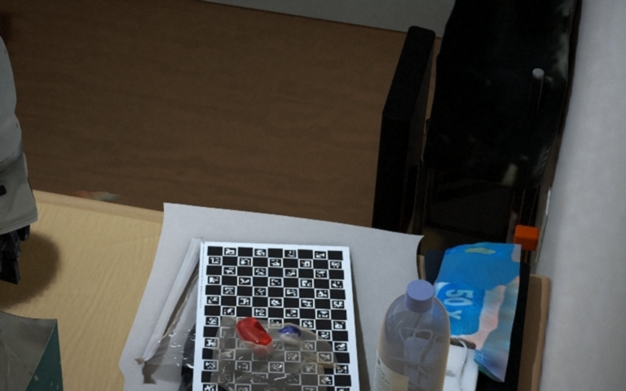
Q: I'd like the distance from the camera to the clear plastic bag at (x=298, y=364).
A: Around 177 cm.
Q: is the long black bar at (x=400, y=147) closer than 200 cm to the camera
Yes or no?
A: No
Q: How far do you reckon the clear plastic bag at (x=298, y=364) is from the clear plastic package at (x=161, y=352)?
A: That's roughly 18 cm.
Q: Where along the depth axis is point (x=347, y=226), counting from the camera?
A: It's roughly 202 cm from the lens.
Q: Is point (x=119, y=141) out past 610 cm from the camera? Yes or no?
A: No
